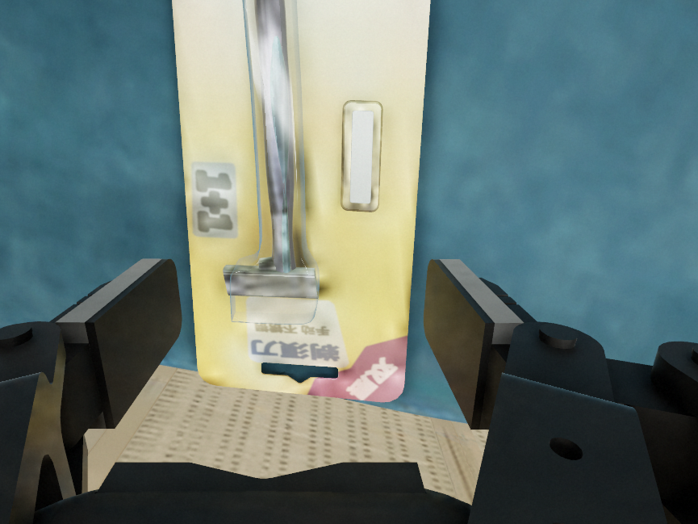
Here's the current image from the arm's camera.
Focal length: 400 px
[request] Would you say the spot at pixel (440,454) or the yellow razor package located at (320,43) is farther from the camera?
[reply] The spot at pixel (440,454)
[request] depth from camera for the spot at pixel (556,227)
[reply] 0.177 meters
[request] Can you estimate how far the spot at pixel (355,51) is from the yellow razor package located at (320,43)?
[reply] 0.013 meters
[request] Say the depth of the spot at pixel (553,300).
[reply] 0.188 meters
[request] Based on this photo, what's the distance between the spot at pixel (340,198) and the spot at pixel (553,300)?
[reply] 0.107 meters
